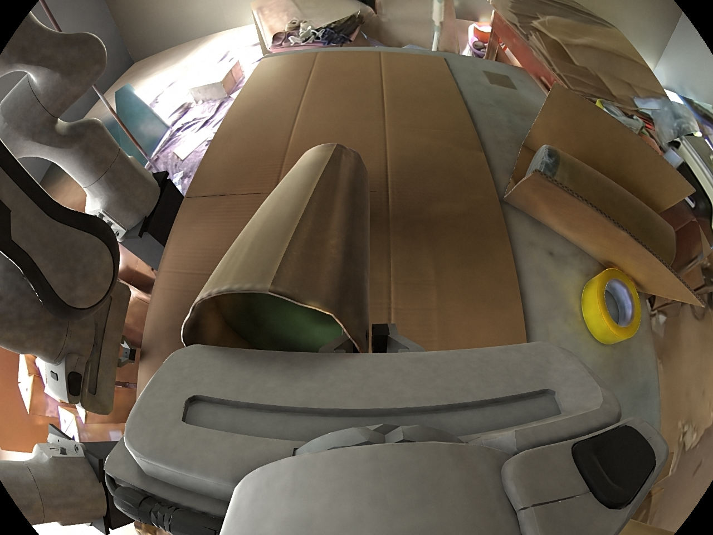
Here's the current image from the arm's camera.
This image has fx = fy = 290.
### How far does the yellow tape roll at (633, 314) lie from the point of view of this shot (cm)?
32.0 cm

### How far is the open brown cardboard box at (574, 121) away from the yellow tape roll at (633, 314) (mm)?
364 mm

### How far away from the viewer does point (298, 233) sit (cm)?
16.5 cm

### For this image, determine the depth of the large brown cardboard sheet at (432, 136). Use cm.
52.6 cm

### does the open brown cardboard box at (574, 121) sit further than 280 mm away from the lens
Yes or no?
yes

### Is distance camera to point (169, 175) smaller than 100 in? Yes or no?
yes

